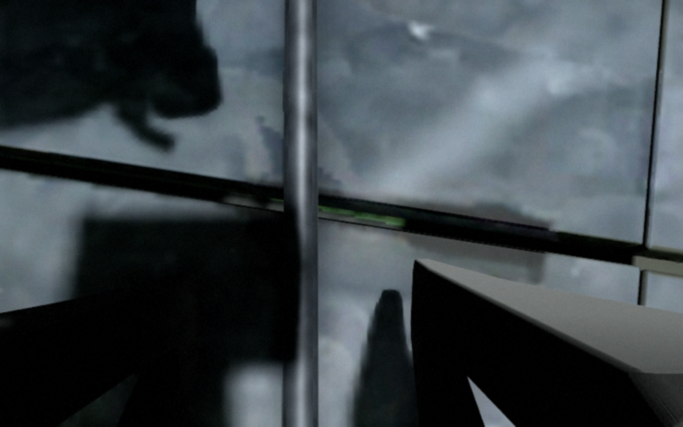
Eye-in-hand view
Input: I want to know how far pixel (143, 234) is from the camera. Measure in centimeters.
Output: The depth is 13.2cm.
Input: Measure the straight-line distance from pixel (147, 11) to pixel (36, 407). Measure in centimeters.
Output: The distance is about 10.5cm.
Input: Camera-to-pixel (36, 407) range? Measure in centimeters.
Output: Estimated at 5.6cm.
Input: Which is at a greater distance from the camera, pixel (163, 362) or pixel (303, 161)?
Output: Pixel (303, 161), by depth.
